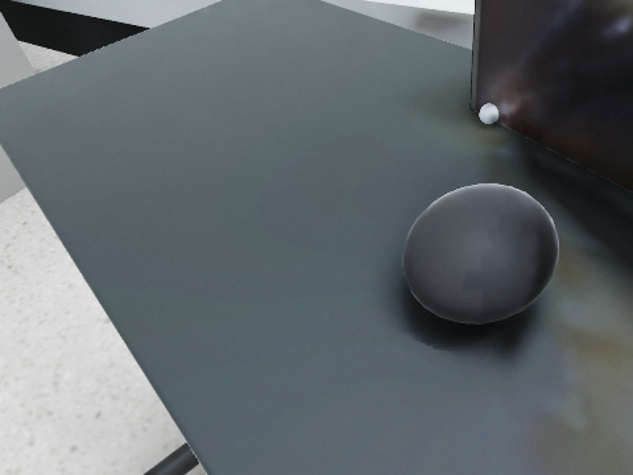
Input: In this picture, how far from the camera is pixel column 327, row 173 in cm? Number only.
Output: 30.3
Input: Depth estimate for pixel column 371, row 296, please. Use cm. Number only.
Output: 23.3
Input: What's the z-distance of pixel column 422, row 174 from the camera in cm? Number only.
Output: 28.7
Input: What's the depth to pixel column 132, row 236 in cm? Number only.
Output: 29.2
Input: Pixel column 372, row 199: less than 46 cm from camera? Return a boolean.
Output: true
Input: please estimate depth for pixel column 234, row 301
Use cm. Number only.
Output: 24.5
